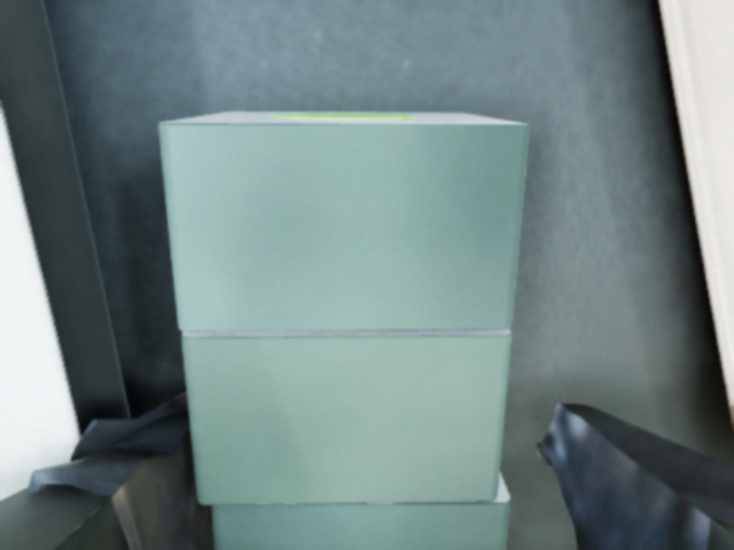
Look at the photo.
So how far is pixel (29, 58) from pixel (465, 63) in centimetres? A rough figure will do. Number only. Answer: 6
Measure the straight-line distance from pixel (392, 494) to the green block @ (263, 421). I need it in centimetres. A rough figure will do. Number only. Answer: 2
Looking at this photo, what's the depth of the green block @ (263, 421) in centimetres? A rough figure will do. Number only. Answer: 7
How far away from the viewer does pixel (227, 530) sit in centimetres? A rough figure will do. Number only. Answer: 7
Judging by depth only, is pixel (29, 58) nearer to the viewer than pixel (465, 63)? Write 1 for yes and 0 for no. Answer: 1
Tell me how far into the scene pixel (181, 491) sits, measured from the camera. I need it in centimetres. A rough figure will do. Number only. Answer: 7
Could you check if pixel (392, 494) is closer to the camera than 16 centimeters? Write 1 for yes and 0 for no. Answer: 1
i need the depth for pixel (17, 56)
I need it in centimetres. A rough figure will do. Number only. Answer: 6
